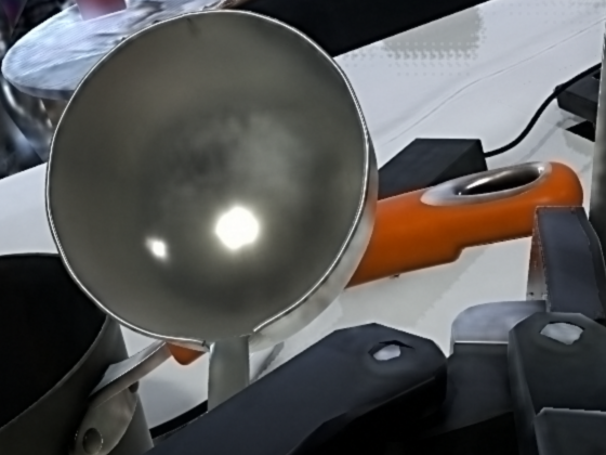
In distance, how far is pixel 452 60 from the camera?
3.074ft

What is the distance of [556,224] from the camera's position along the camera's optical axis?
0.157 meters

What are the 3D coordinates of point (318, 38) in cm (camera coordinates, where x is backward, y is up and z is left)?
(-123.0, 19.9, -1.6)

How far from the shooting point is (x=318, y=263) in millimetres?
265

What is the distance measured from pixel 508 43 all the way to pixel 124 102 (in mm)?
715

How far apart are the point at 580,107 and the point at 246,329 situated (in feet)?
1.701

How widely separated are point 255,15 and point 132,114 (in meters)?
0.042

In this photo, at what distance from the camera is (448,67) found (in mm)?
923

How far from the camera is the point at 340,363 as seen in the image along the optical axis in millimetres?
118

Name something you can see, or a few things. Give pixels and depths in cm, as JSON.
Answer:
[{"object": "metal ladle", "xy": [169, 236], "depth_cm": 27.4}]

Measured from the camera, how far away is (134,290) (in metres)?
0.261

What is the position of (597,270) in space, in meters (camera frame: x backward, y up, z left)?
(-0.143, -0.005, -0.036)

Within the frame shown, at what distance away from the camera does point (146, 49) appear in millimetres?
252

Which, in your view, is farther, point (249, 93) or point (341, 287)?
point (249, 93)

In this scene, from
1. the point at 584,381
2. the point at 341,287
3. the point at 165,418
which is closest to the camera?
the point at 584,381

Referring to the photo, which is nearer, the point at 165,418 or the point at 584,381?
the point at 584,381

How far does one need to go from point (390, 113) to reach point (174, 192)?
1.972ft

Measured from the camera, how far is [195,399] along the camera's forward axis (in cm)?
58.0
